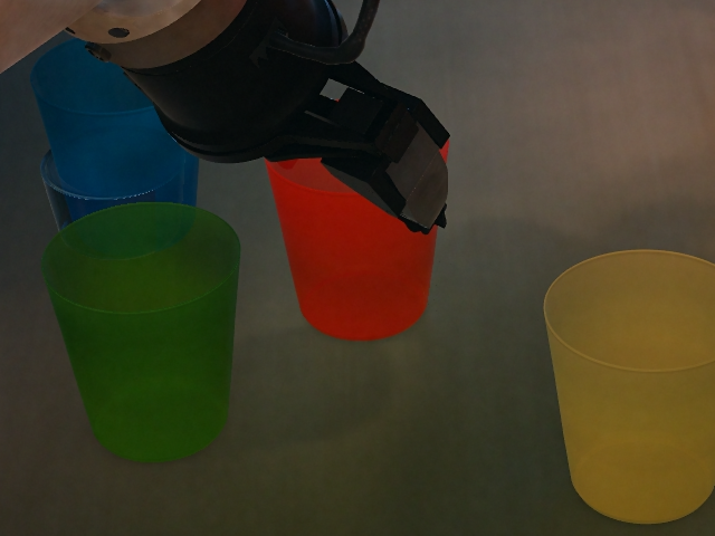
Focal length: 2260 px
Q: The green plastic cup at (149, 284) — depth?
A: 93 cm
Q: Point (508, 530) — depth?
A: 86 cm
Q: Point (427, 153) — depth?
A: 86 cm
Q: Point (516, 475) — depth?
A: 89 cm
